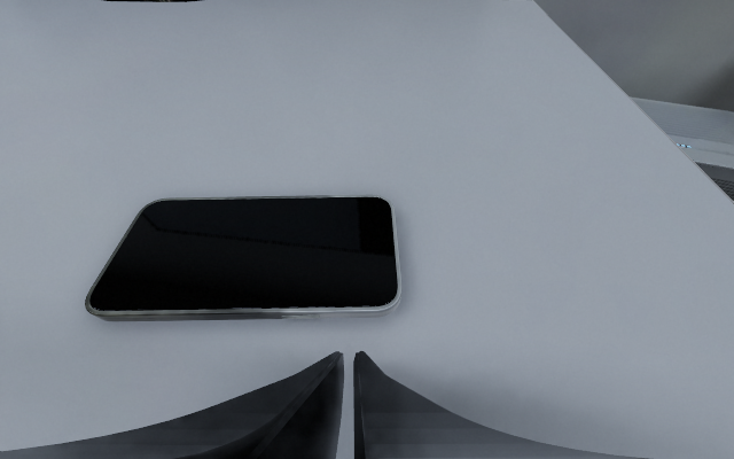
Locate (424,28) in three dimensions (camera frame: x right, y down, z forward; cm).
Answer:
(7.5, -26.0, 38.3)

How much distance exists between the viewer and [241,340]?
135 millimetres

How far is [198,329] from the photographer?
13.8cm

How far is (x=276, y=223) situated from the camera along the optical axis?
0.166 meters

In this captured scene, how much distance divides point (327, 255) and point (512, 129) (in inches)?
7.40

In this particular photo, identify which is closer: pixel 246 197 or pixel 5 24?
pixel 246 197

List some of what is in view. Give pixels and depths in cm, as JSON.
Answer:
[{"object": "black phone", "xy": [267, 241], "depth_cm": 15.8}]

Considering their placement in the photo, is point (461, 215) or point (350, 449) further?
point (461, 215)

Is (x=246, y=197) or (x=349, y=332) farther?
(x=246, y=197)

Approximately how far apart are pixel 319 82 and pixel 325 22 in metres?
0.171

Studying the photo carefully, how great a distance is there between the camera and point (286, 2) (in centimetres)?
45.4

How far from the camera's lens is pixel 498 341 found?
0.440 feet

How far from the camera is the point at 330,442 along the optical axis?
6.8 cm

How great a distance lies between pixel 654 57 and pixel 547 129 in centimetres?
81.1

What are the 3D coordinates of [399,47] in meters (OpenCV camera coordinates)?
(0.038, -0.211, 0.344)

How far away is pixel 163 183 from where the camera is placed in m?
0.201

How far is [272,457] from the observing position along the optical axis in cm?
3.0

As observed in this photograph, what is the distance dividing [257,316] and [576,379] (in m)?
0.140
